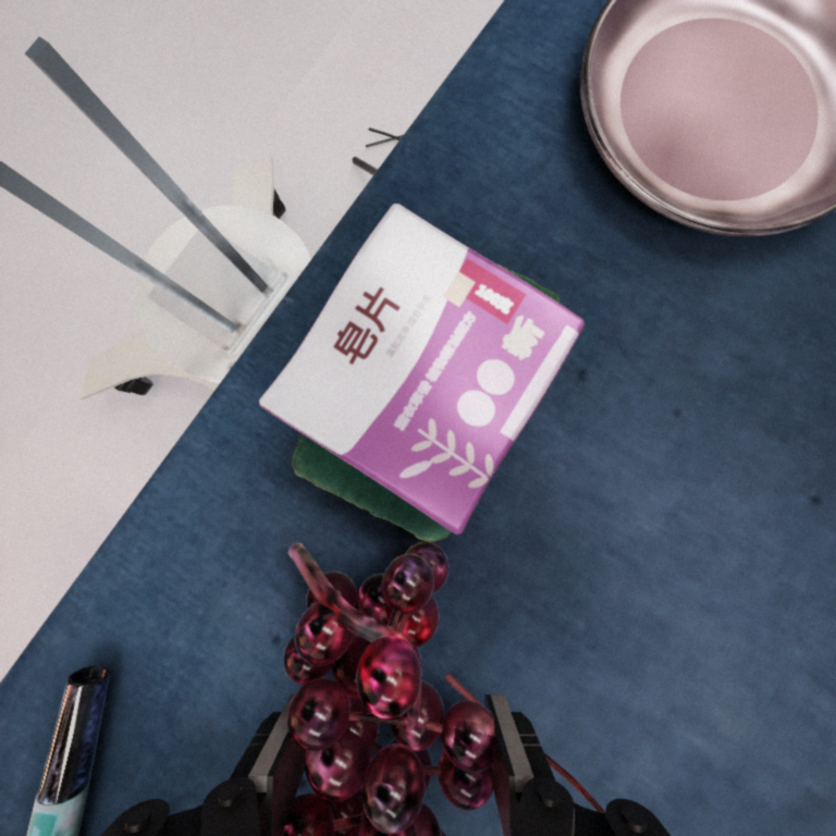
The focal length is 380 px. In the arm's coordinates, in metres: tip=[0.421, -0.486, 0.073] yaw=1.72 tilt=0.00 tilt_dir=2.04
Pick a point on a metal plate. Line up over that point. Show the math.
Metal plate: pixel (755, 234)
Where the gripper would land: (400, 679)
Error right in the picture: about 0.153 m
Error up in the picture: about 0.190 m
Picture right, in the arm's axes = (cos(yaw), sin(yaw)) = (cos(1.72), sin(1.72)) = (-0.149, 0.989)
Picture up, in the arm's axes = (-sin(yaw), cos(yaw)) = (-0.989, -0.149)
Move = error right * picture right + error up * picture up = 0.153 * (-0.149, 0.989) + 0.190 * (-0.989, -0.149) = (-0.211, 0.123) m
New position = tip + move = (0.421, -0.486) + (-0.211, 0.123) = (0.210, -0.363) m
Length of the move = sqrt((-0.211)^2 + 0.123^2) = 0.244 m
Lined up before the move (within 0.02 m)? 0.244 >= 0.02, so no
